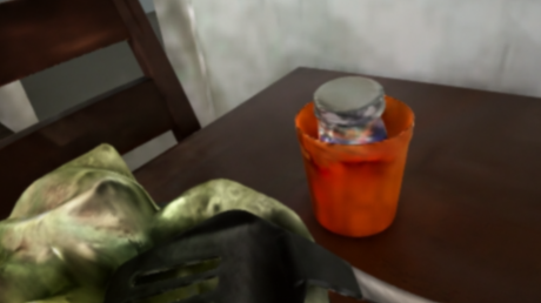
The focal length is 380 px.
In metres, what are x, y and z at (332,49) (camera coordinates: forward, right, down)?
(0.578, 0.091, -0.152)

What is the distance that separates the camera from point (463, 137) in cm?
38.0

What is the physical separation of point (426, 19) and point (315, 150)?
0.32 metres

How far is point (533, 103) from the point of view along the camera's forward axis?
419mm

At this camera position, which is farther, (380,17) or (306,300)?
(380,17)

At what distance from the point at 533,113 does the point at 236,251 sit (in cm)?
37.7

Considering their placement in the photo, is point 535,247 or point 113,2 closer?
point 535,247

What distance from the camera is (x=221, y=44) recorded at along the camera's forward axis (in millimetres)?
722

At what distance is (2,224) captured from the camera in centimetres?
18.2

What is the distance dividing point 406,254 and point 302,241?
0.491ft

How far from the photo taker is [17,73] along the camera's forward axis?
1.184 ft

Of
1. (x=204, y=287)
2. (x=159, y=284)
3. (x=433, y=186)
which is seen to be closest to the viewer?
(x=159, y=284)

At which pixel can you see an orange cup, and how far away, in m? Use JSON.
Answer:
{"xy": [361, 186], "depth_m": 0.253}

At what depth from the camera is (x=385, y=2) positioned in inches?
19.56

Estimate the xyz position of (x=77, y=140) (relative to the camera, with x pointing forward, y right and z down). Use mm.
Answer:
(401, -213, -12)

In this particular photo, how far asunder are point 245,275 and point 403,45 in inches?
17.61

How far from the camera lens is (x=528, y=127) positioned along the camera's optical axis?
383 mm

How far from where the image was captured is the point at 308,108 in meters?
0.29
